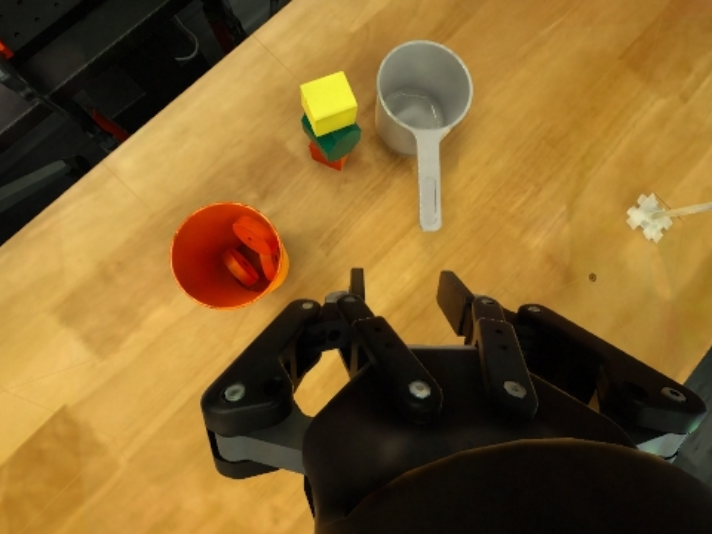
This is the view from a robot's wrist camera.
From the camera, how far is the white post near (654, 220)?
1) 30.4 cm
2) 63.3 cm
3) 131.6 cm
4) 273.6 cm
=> 1) 30.4 cm
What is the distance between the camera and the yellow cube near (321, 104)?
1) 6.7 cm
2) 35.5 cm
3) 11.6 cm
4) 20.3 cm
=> 4) 20.3 cm
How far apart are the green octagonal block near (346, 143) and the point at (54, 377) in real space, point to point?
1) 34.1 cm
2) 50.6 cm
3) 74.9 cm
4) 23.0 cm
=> 1) 34.1 cm
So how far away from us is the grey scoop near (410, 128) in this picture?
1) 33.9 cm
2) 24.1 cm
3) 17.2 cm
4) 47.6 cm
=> 2) 24.1 cm
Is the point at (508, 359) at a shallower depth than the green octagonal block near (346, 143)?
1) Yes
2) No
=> 1) Yes
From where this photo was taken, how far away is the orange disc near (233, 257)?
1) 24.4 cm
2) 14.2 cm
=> 1) 24.4 cm
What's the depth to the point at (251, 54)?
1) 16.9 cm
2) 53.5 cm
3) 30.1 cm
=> 3) 30.1 cm
